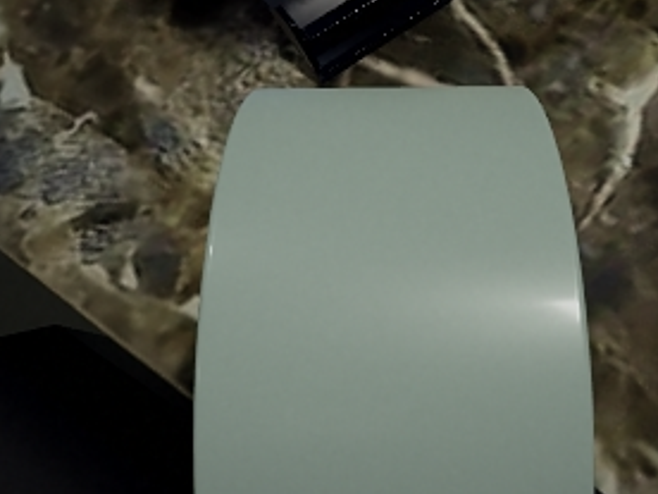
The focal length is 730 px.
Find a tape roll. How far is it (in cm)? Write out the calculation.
Position in the image: (437, 320)
Endpoints: (193, 388), (590, 383)
Size in pixels = sqrt((590 - 193)**2 + (388 - 383)**2) = 397 px
Actual size ~ 4.7 cm
Depth = focal length * actual size / size in pixels = 730 * 4.7 / 397 = 8.6 cm
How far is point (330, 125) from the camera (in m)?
0.109
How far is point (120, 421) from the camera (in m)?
0.684
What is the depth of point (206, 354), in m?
0.087
